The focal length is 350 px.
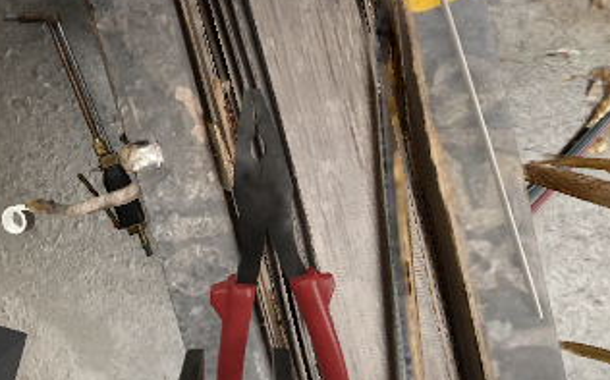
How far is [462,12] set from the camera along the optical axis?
171 millimetres

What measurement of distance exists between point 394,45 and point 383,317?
0.425ft

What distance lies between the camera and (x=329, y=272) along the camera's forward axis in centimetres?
17.2

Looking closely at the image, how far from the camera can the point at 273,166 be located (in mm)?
155

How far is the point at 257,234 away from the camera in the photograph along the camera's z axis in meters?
0.16

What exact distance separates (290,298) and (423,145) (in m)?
0.10

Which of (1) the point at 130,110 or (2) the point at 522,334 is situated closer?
(1) the point at 130,110

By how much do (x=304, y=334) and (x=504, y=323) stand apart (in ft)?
0.33

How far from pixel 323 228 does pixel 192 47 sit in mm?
103

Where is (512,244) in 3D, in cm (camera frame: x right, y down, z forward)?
(9.9, 2.4, 19.5)

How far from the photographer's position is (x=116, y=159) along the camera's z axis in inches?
25.77

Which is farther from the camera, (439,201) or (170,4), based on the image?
(439,201)

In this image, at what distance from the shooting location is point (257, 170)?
154 millimetres

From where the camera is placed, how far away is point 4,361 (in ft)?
2.13

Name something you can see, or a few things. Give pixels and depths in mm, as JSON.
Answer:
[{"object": "red handled pliers", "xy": [259, 207], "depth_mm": 156}, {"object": "blowtorch", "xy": [112, 178], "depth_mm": 649}]

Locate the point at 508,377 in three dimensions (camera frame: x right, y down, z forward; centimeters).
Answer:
(9.8, 9.0, 20.7)

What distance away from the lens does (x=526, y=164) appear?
0.22 metres

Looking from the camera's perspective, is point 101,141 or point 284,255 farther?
point 101,141
